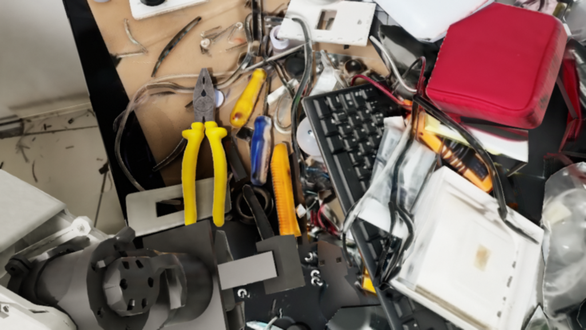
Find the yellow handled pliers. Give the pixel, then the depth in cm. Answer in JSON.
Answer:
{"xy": [216, 133], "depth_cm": 62.8}

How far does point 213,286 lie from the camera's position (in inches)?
15.86

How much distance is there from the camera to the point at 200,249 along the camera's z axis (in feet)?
1.356

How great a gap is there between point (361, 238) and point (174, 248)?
0.723ft

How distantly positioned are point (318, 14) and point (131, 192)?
354 millimetres

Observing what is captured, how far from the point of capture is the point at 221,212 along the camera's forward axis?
597 mm

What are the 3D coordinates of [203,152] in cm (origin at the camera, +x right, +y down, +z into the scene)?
(-12.1, -1.7, 65.2)

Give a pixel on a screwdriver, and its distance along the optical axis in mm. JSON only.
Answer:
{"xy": [263, 158], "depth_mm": 621}

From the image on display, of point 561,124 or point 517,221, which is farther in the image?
point 561,124

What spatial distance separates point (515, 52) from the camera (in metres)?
0.590

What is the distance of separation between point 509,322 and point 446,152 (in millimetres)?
206

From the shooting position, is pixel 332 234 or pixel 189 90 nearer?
pixel 332 234

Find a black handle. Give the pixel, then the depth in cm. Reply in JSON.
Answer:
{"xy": [250, 199], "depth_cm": 60.7}

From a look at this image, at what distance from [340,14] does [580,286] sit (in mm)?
456

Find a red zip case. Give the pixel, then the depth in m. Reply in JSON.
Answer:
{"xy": [480, 62], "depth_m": 0.585}

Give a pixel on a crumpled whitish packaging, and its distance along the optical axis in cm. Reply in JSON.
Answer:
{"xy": [391, 146], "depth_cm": 58.8}

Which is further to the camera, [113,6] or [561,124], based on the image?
[113,6]

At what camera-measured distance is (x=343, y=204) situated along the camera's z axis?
0.556 metres

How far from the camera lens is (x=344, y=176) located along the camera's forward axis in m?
0.562

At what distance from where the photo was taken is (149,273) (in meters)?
0.304

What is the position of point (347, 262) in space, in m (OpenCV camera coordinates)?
(0.068, 0.122, 0.604)

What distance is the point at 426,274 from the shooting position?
0.535 meters
